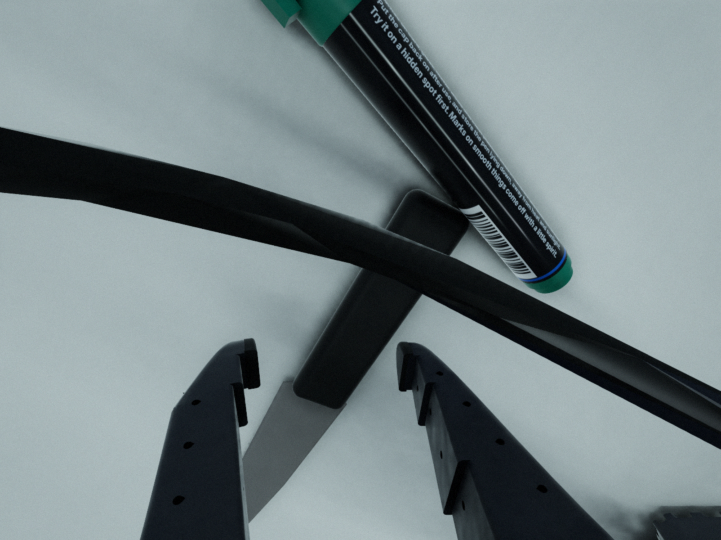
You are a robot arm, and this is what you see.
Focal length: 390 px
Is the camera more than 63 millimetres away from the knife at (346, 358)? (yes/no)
yes
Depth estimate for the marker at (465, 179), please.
approx. 101 millimetres
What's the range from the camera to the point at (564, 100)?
approx. 108 millimetres
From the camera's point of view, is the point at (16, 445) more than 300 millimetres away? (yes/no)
no
